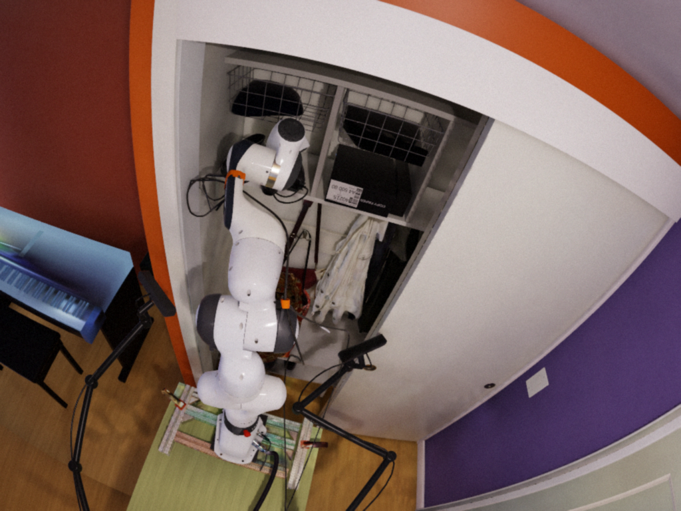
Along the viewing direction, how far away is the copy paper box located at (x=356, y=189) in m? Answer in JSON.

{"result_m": 1.111}

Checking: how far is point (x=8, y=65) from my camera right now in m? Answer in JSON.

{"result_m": 1.103}

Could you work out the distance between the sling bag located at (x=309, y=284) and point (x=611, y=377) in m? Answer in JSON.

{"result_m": 1.484}

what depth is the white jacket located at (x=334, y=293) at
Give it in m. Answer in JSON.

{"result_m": 1.678}

